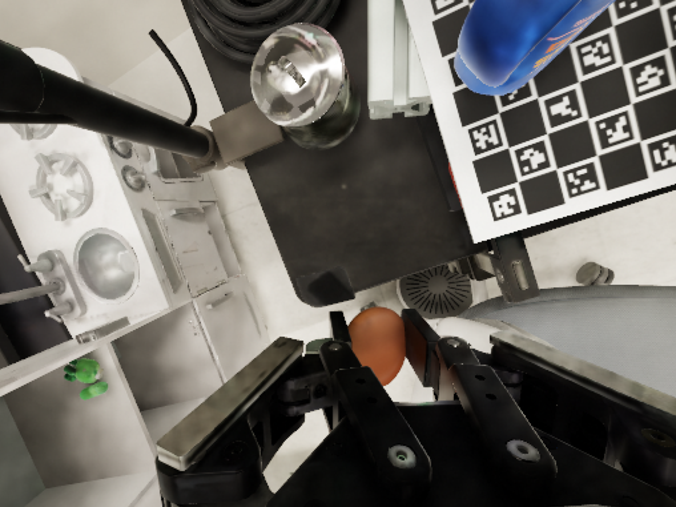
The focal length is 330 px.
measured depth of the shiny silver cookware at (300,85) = 185 millimetres.
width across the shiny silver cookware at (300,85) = 55 millimetres.
